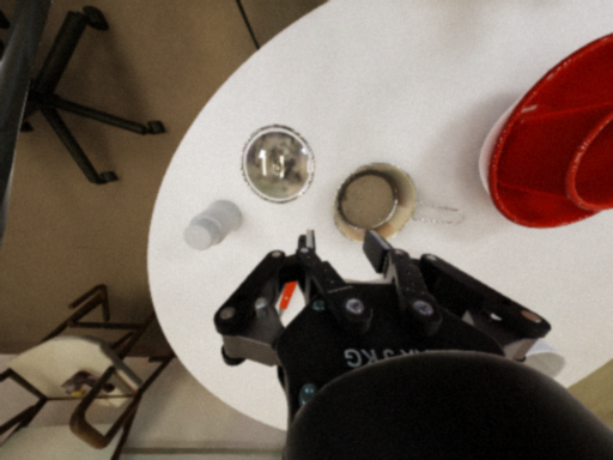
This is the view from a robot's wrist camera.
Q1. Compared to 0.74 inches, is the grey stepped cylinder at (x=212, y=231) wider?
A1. Yep

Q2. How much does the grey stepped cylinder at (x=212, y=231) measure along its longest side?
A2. 7.5 centimetres

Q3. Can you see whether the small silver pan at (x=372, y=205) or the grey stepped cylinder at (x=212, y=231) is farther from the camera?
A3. The small silver pan

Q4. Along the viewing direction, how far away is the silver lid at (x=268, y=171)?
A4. 21.8 centimetres

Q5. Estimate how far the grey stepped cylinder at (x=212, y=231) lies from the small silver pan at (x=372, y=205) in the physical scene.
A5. 19.6 centimetres

